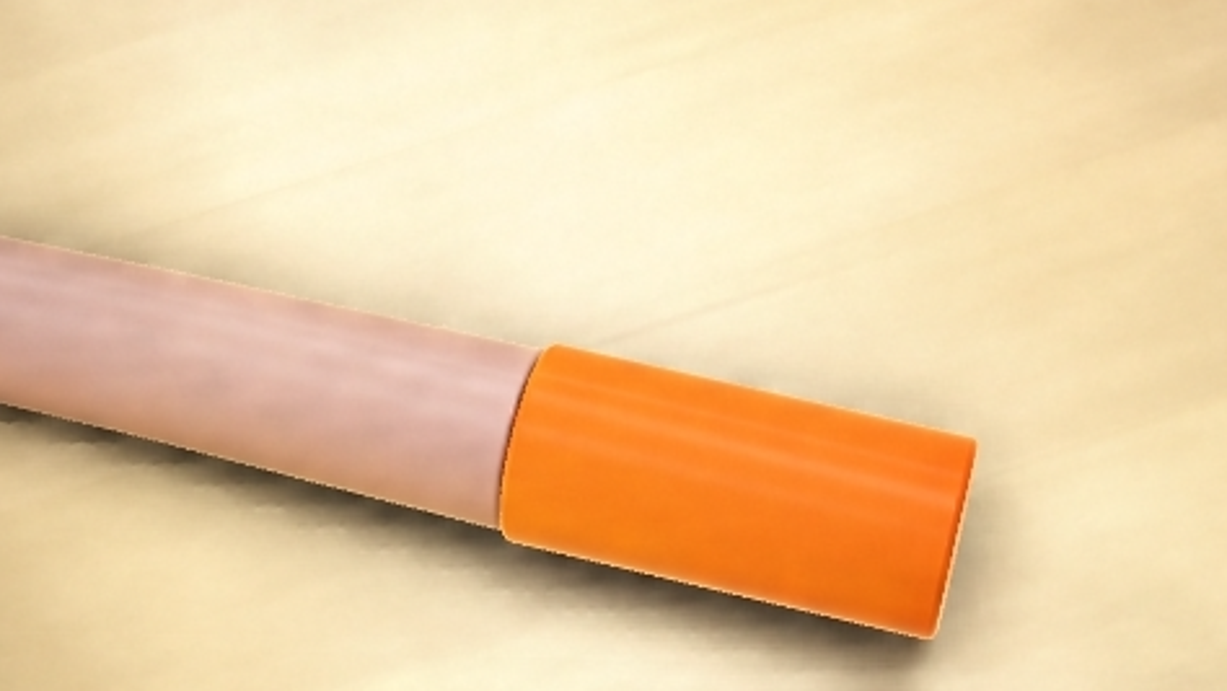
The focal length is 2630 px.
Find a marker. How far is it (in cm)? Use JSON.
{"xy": [345, 394], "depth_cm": 24.2}
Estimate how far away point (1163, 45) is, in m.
0.27
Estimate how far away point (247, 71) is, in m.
0.28
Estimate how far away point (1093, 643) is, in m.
0.24
